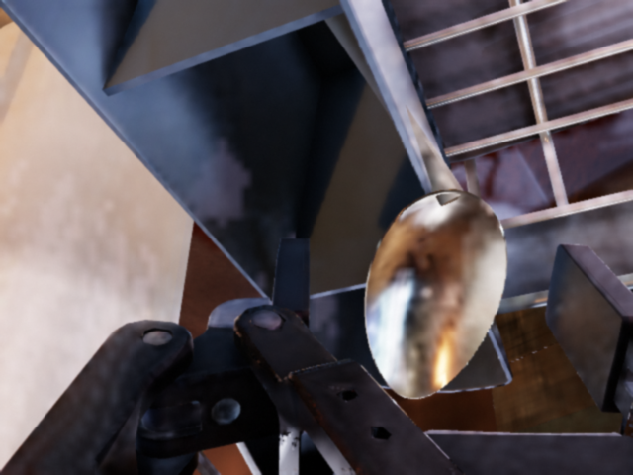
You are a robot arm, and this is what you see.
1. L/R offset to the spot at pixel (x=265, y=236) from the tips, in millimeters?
left 42
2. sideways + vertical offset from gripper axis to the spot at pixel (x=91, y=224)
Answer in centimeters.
left 10.3; down 1.3
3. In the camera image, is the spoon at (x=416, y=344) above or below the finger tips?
below
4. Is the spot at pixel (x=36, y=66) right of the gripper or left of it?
left
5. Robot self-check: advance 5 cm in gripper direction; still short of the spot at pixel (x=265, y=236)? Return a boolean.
false
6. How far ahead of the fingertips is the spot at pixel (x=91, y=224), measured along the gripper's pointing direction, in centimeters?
6.6
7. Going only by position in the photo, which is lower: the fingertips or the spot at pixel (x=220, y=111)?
the fingertips
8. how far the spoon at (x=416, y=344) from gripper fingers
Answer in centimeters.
2.9
